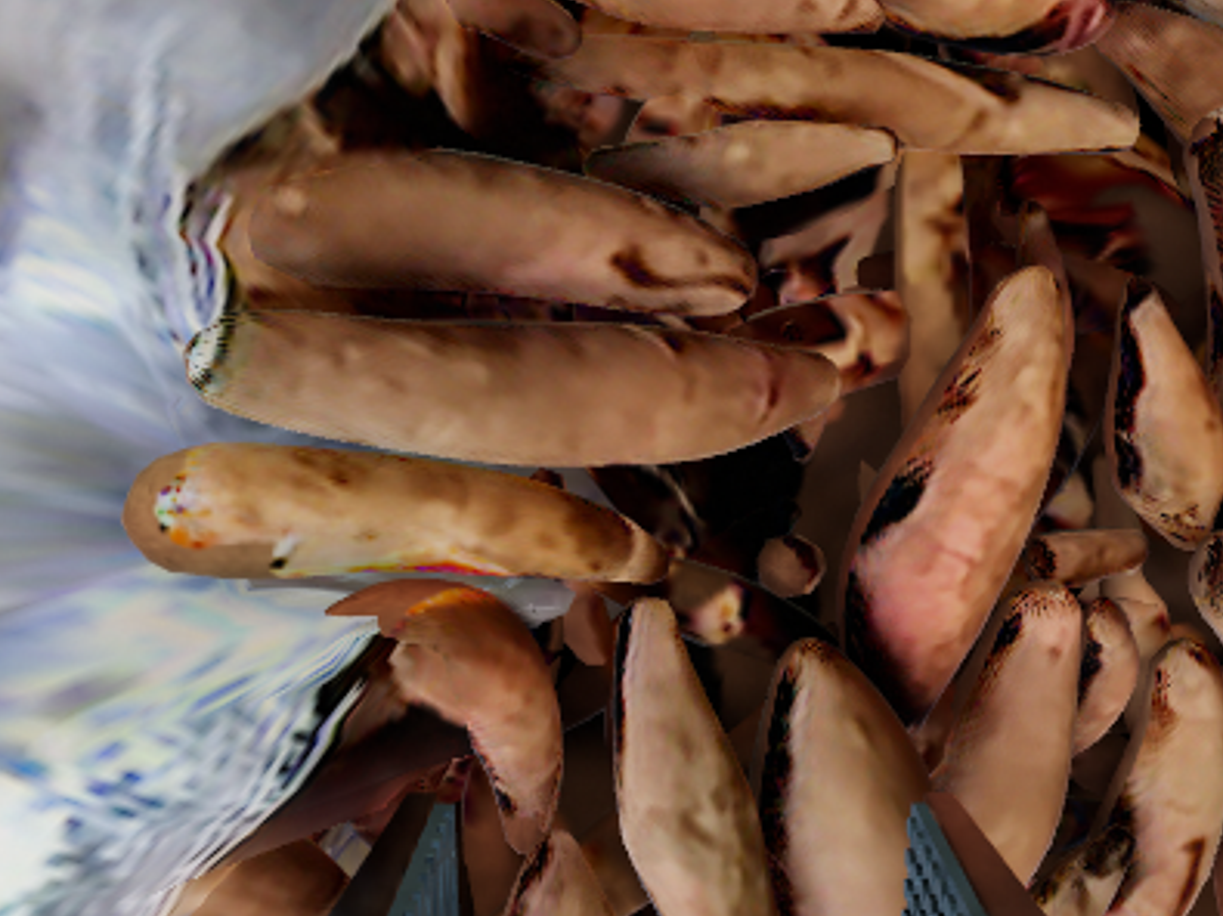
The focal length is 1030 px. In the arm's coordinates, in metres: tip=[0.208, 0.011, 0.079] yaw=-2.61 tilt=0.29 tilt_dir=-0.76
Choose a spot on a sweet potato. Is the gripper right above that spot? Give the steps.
Sweet potato: at (704, 840)
Spot straight below the gripper: (683, 820)
Gap right in the picture ~ 0.004 m
Gap up in the picture ~ -0.003 m
Picture right, in the arm's axes = (cos(yaw), sin(yaw)) = (cos(-2.61), sin(-2.61)) = (-0.862, -0.507)
Picture up, in the arm's axes = (-sin(yaw), cos(yaw)) = (0.507, -0.862)
Move = gap right * picture right + gap up * picture up = 0.004 * (-0.862, -0.507) + (-0.003) * (0.507, -0.862) = (-0.005, 0.001) m
New position = tip + move = (0.208, 0.011) + (-0.005, 0.001) = (0.203, 0.012) m
Distance to move = sqrt((-0.005)**2 + 0.001**2) = 0.005 m
Lined up (within 0.02 m)? 0.005 < 0.02, so yes
